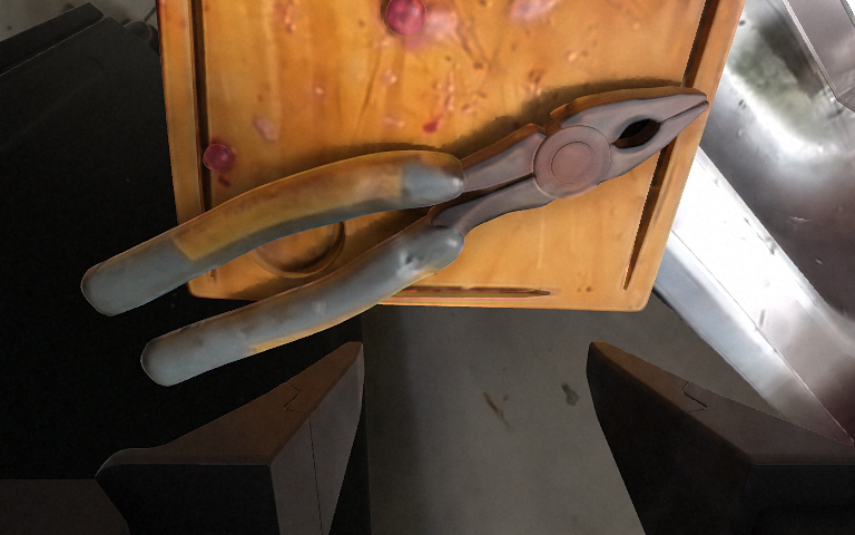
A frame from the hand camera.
The pliers at pixel (178,255) are located 0.106 m from the end effector's fingertips.
Centering the claw on the spot at pixel (70,455) means moving it 0.225 m to the left and 0.182 m down.
The fingertips would draw level with the spot at pixel (373,272) after a forward move of 0.055 m.
From the fingertips, the distance to the spot at pixel (536,292) comes to 0.091 m.
The side offset from the fingertips to the spot at pixel (373,272) works out to 0.031 m to the left.
